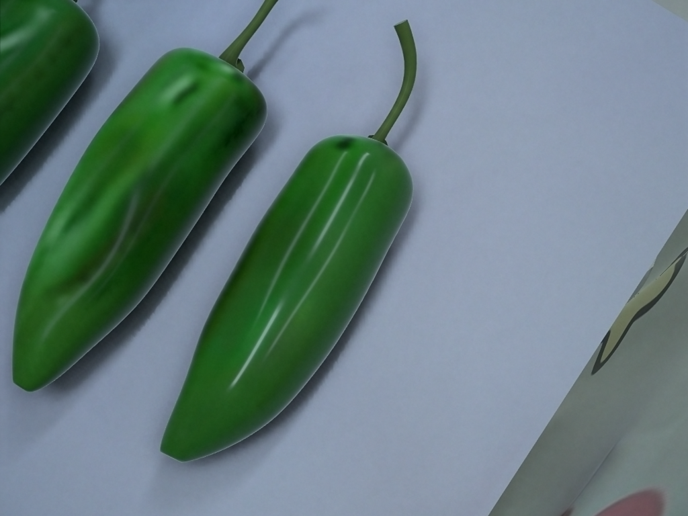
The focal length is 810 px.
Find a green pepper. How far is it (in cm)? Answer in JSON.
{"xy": [300, 303], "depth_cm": 23.9}
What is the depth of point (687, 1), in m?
1.23
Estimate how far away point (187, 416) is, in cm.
23.7
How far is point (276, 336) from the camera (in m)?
0.24
